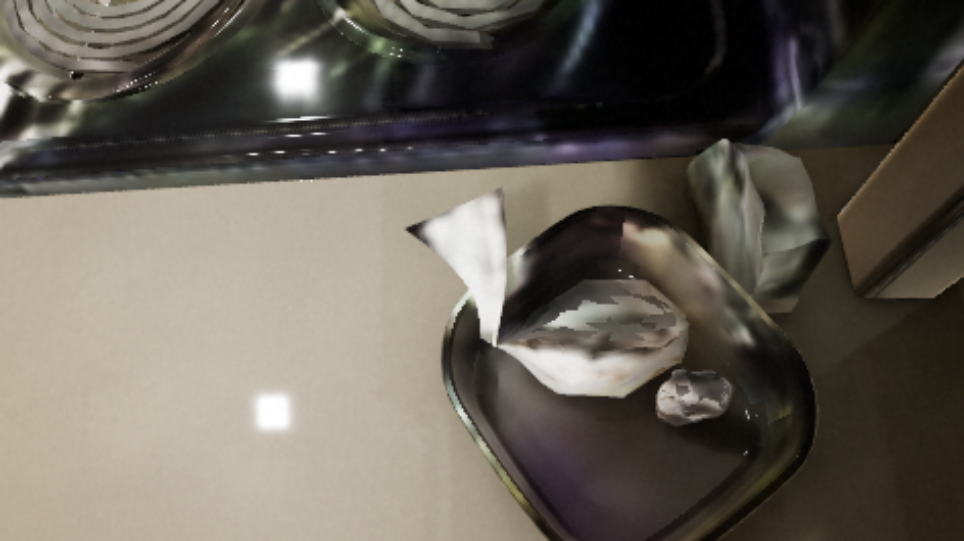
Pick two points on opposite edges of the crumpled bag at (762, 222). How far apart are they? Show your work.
Real size ≈ 8.4 cm
Edge pixels: (730, 140), (794, 305)
Apparent size = √((794 - 730)² + (305 - 140)²) = 177 px
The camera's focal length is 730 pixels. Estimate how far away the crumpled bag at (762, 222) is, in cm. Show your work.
Depth = focal length · real size / apparent size = 730 · 8.4 / 177 = 34.6 cm
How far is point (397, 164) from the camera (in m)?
0.46
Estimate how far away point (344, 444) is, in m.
0.38
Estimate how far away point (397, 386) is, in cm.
38.8
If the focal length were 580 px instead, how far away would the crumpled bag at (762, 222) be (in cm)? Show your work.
Depth = focal length · real size / apparent size = 580 · 8.4 / 177 = 27.5 cm
